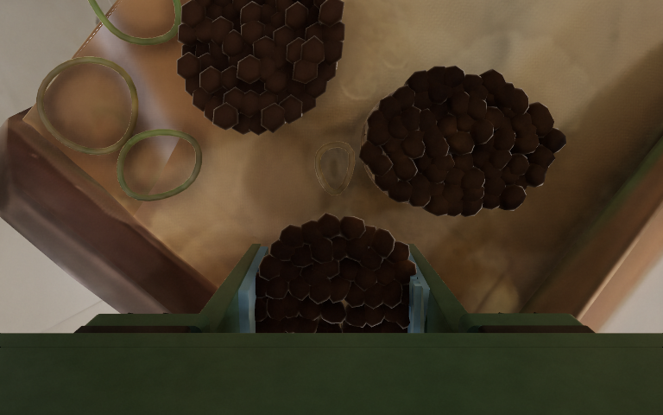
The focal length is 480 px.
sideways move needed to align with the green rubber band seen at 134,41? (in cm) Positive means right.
-8.3
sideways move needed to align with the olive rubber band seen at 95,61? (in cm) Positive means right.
-10.0
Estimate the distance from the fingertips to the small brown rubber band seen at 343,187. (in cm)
4.4
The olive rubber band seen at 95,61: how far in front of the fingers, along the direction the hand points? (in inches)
1.3
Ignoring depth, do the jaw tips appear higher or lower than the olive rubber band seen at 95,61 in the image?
lower
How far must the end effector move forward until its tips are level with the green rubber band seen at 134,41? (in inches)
1.2
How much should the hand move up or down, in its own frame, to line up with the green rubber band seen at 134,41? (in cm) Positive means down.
-9.0
